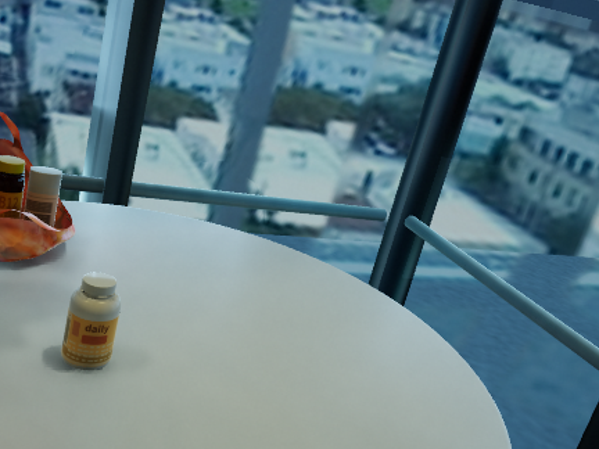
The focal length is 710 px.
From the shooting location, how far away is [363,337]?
1.03 metres

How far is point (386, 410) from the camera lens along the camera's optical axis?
857 mm

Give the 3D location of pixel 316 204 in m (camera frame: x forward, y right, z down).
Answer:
(2.046, 0.050, -0.058)

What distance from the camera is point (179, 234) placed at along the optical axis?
4.028 ft

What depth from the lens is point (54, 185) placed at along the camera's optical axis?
39.63 inches

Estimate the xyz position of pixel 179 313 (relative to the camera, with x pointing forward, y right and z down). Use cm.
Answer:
(95.5, -16.2, 12.1)

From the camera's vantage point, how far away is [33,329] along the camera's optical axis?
827 mm

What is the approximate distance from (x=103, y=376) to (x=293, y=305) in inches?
14.43

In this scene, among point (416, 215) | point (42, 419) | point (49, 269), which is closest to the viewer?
point (42, 419)

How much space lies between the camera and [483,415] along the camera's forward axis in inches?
35.78

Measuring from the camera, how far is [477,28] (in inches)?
83.90

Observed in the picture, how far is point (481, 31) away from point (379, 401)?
1.56 meters

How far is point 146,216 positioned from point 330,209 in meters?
0.88

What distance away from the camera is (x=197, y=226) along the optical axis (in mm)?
1289

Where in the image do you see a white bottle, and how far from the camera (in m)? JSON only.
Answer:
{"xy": [82, 341], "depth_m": 0.759}

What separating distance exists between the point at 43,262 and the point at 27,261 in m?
0.02

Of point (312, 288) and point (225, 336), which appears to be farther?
point (312, 288)

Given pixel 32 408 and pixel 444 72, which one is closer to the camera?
pixel 32 408
